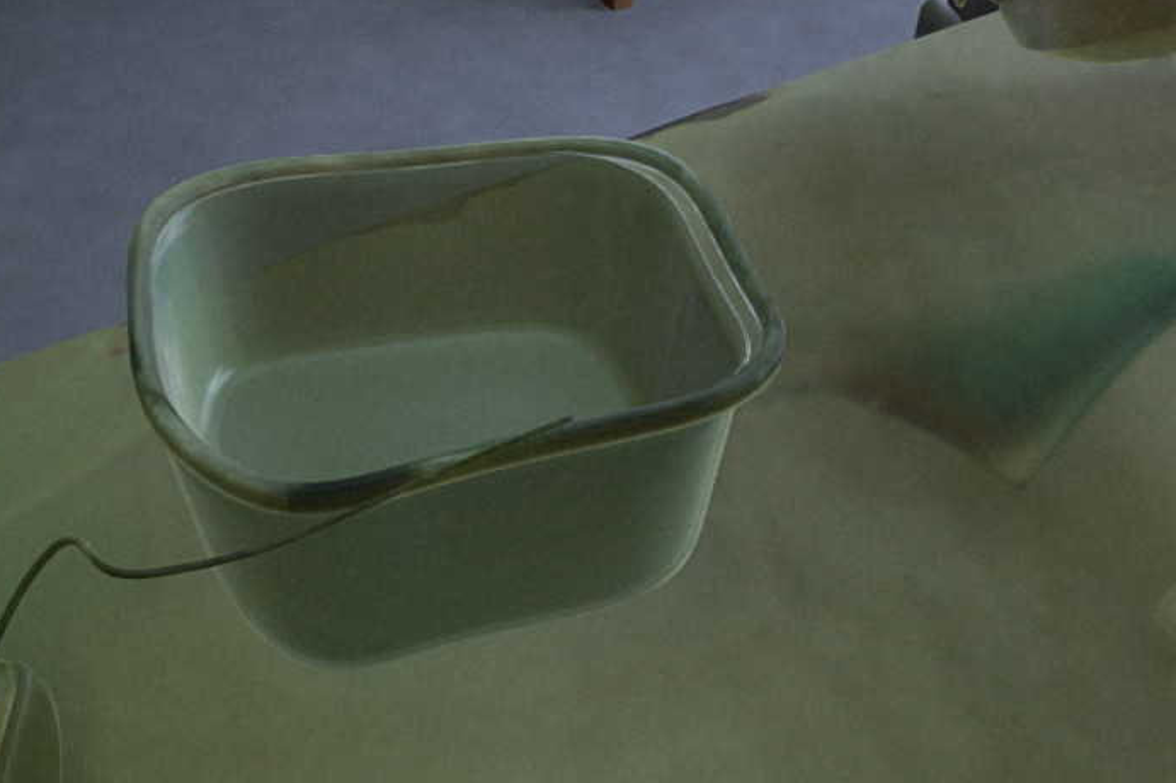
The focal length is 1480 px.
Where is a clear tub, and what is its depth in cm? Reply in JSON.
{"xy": [445, 339], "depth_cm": 44.7}
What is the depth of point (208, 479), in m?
0.32
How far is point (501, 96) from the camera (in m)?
1.91
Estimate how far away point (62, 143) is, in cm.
182.8
